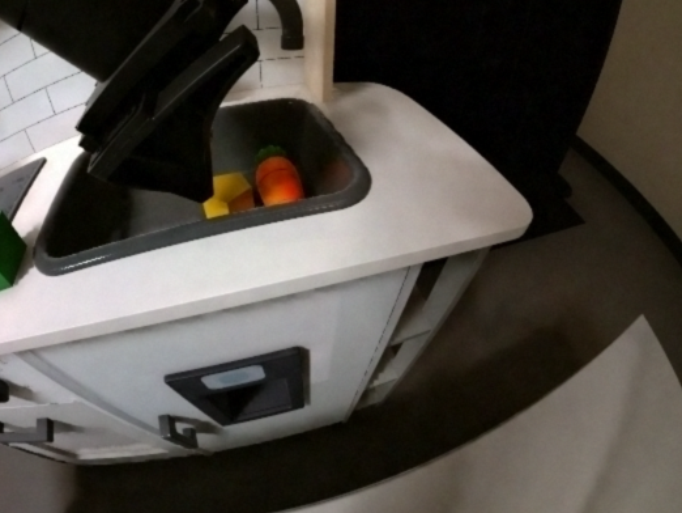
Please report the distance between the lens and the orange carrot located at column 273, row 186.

Approximately 24 centimeters.

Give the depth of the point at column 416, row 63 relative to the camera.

The depth is 107 centimeters.

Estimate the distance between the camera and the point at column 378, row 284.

Its depth is about 20 centimeters.

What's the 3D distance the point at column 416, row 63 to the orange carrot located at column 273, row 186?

~115 centimeters

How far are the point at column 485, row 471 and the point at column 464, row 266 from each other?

I get 18 centimeters.

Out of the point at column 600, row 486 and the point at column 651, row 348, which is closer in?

The point at column 600, row 486.

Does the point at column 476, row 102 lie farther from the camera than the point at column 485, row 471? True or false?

True.

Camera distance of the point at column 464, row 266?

I'd estimate 27 centimeters.

